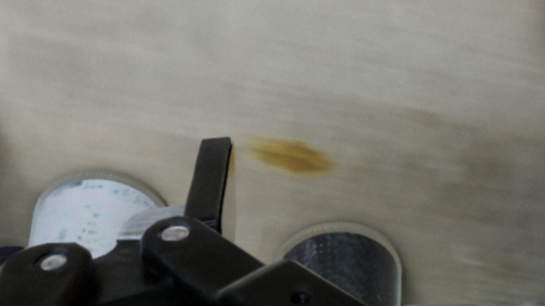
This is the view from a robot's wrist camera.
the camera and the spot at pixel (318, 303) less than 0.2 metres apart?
Yep.

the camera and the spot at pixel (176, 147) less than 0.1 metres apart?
Nope.

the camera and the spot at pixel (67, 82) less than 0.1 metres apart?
Nope.

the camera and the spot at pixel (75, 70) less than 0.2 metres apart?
Nope.

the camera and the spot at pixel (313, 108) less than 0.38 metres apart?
Yep.

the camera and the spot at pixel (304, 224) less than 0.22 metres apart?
Nope.

